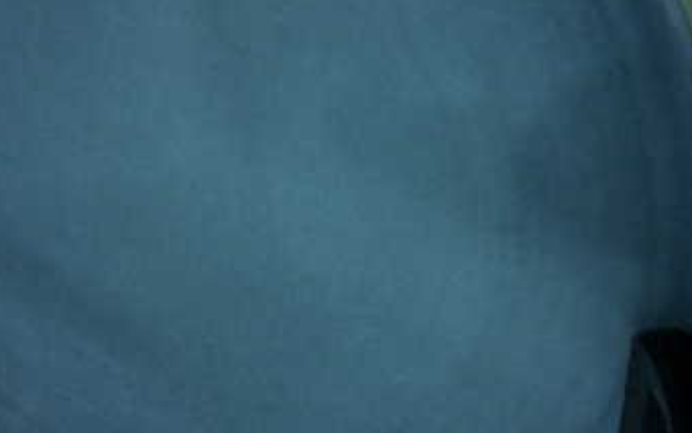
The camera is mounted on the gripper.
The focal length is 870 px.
Input: What distance is pixel column 627, row 33 from the camera at? Report lengths in meters. Digits only.
Output: 0.099
Input: What distance is pixel column 564, row 267 from the camera at? Report lengths in meters. Digits only.
Output: 0.127
Input: What distance is pixel column 35, row 171 from the camera at? Report lengths in meters. Digits only.
Output: 0.169
Input: What distance is pixel column 595, row 381 from the camera at? Report lengths in meters. Digits only.
Output: 0.133
Input: What distance is pixel column 318, row 72 from the camera at? Report lengths in meters. Digits only.
Output: 0.129
